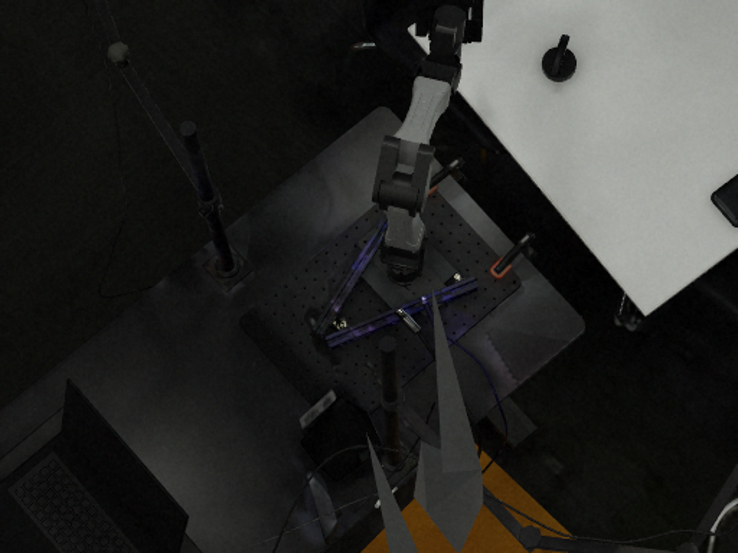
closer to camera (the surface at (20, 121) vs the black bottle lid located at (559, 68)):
the black bottle lid located at (559, 68)
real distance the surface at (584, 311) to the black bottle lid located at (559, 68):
0.83 metres
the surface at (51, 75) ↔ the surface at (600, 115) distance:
1.48 metres
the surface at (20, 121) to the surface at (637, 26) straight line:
1.56 metres
